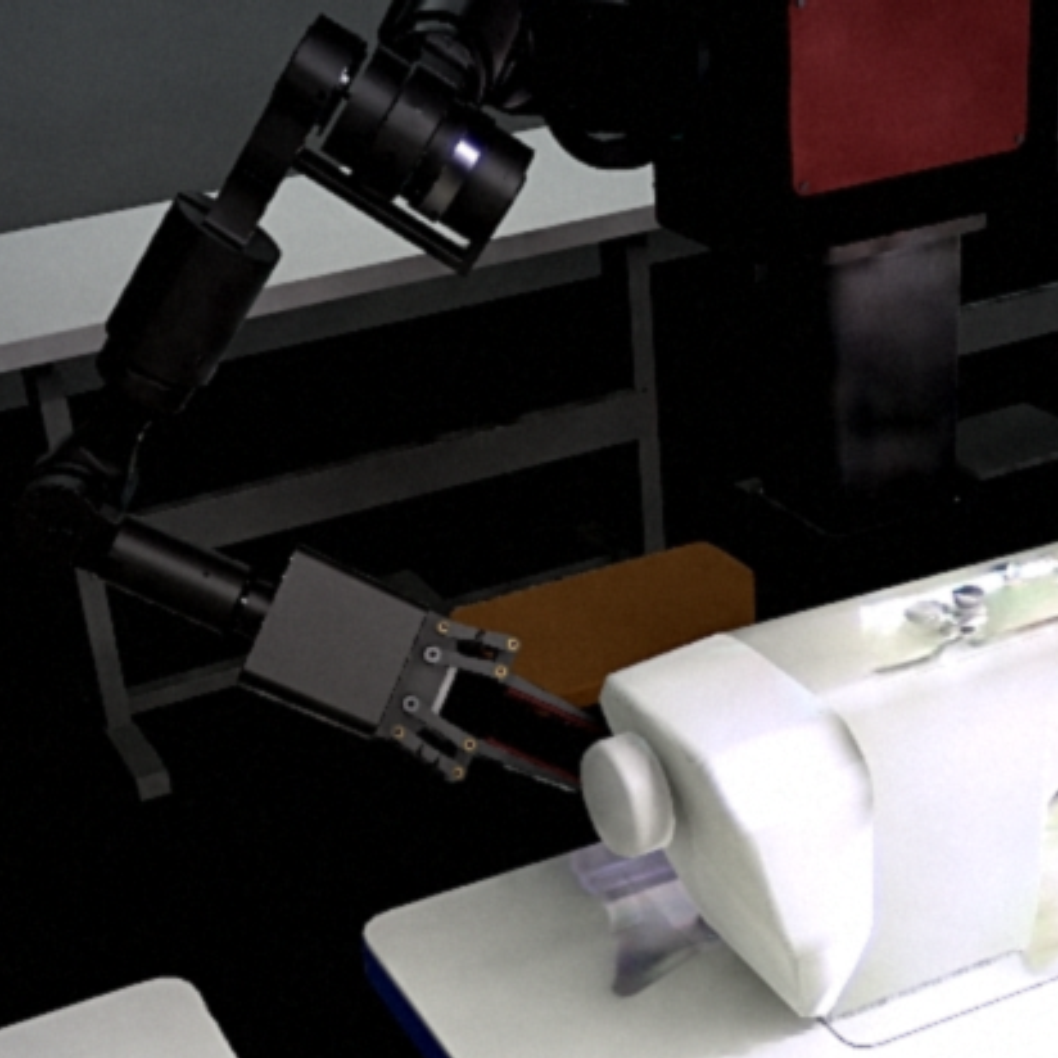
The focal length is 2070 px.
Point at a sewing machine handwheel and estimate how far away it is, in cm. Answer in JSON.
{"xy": [645, 810], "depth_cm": 119.3}
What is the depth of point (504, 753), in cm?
133.6
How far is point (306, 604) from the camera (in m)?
1.31
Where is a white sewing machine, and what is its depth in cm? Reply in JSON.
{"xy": [851, 838], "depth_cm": 117.3}
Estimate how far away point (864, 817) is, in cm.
116.9
